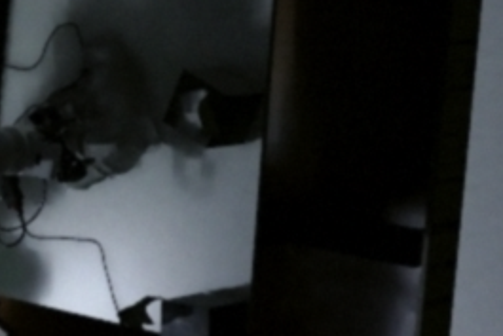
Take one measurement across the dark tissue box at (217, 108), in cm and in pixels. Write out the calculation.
Actual size ≈ 15.9 cm
Edge pixels: (174, 91), (253, 123)
Size in the image = √((253 − 174)² + (123 − 91)²) = 85 px
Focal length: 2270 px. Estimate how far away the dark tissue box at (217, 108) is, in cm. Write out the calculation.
Depth = focal length × actual size / size in the image = 2270 × 15.9 / 85 = 424.6 cm
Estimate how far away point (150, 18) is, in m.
4.252
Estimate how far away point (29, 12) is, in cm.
443.4
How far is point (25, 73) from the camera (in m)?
4.442
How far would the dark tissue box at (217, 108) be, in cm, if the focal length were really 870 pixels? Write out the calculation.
Depth = focal length × actual size / size in the image = 870 × 15.9 / 85 = 162.7 cm
